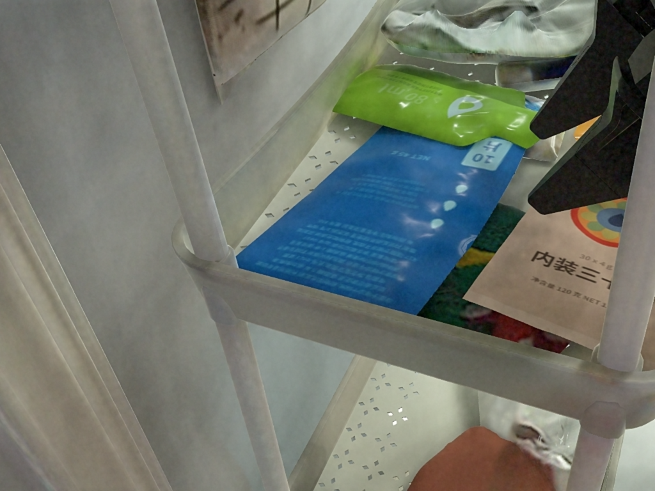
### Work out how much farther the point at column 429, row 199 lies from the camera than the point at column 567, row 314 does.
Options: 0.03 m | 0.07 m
0.07 m

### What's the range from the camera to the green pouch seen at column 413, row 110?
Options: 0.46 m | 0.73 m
0.46 m

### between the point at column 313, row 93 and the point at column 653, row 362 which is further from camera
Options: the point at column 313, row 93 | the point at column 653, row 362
the point at column 313, row 93

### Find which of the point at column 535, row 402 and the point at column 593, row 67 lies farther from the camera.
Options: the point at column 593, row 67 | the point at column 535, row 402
the point at column 593, row 67

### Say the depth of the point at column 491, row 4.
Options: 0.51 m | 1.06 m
0.51 m

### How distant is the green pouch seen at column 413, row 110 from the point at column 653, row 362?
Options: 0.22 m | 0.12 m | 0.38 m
0.22 m

